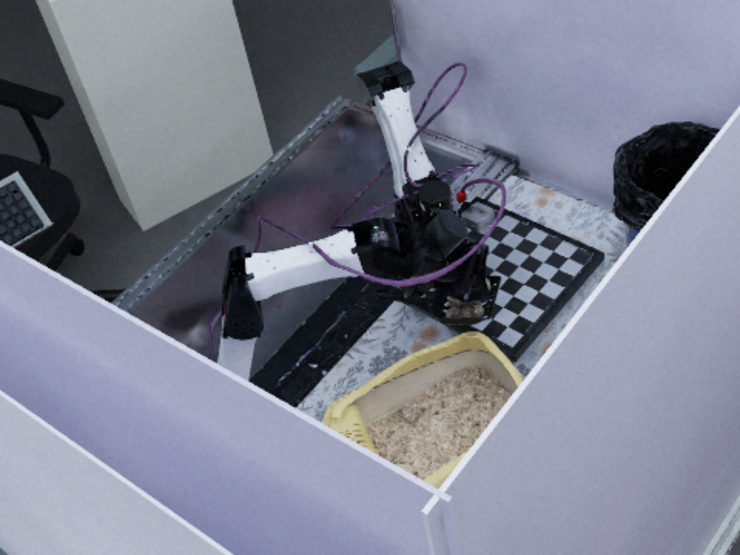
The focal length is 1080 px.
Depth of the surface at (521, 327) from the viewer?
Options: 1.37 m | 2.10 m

2.10 m

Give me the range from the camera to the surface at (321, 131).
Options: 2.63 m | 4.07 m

2.63 m

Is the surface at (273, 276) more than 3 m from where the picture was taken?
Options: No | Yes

No

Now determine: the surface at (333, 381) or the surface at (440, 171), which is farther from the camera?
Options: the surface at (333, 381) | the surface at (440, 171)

the surface at (440, 171)

